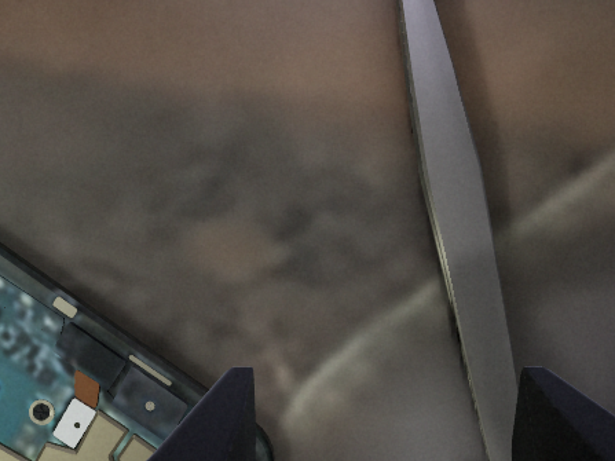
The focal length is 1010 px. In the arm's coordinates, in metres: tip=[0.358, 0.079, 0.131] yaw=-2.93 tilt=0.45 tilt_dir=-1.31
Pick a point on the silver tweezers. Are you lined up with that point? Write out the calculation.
Silver tweezers: pixel (428, 81)
Going straight down, the gripper lands at: (371, 338)
Gap right in the image: about 0.009 m
Gap up in the image: about 0.044 m
Image right, in the arm's axes = (cos(yaw), sin(yaw)) = (cos(-2.93), sin(-2.93)) = (-0.978, -0.210)
Image up, in the arm's axes = (-sin(yaw), cos(yaw)) = (0.210, -0.978)
Move = gap right * image right + gap up * image up = 0.009 * (-0.978, -0.210) + 0.044 * (0.210, -0.978) = (0.000, -0.045) m
New position = tip + move = (0.358, 0.079) + (0.000, -0.045) = (0.358, 0.034) m
Distance to move = sqrt(0.000^2 + (-0.045)^2) = 0.045 m
Lined up (within 0.02 m)? 0.045 >= 0.02, so no
